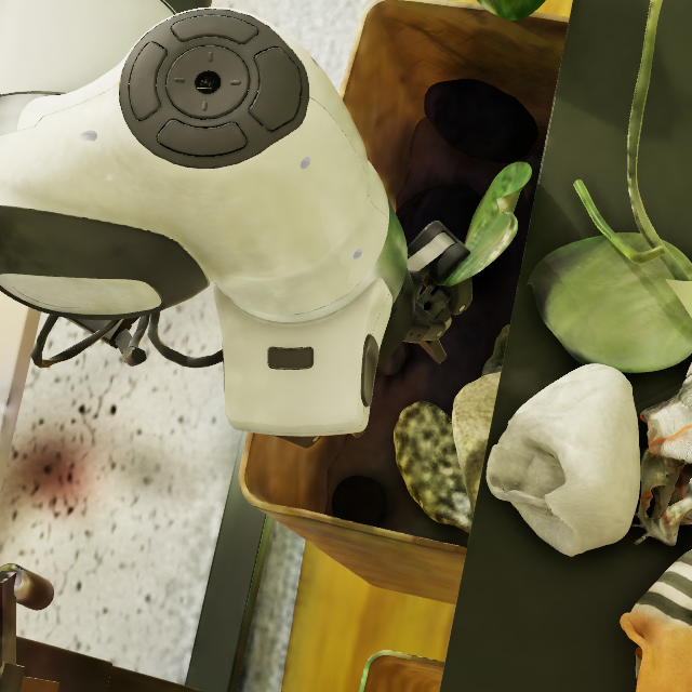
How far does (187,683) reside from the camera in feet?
7.44

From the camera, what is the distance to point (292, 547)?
236.7 cm

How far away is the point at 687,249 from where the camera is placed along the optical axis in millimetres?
848

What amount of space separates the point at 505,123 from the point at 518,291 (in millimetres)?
192

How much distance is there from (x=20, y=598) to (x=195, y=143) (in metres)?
0.89

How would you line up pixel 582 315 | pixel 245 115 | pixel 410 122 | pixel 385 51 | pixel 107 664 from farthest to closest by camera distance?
pixel 107 664
pixel 410 122
pixel 385 51
pixel 582 315
pixel 245 115

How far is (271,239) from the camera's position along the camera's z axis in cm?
65.9

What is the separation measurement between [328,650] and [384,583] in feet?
3.92

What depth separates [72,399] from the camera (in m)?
2.51

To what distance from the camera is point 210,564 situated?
2387 mm

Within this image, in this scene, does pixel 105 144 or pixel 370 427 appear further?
pixel 370 427

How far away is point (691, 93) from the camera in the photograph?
87.2cm

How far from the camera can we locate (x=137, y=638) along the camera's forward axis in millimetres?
2381

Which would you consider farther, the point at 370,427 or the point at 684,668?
the point at 370,427

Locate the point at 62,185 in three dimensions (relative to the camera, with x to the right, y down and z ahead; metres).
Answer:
(-0.112, -0.063, 0.656)

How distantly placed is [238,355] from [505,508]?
173 millimetres

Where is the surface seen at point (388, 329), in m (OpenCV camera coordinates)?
(0.021, -0.008, 0.797)
